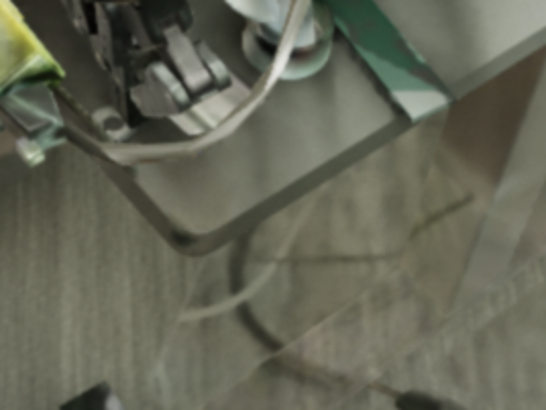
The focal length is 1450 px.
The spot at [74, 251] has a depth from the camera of 1.511m.
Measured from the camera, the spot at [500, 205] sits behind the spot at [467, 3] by 0.498m.
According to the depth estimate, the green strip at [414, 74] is 0.704m from the camera.
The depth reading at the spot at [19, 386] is 1.424m.
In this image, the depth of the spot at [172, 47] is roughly 0.583m.
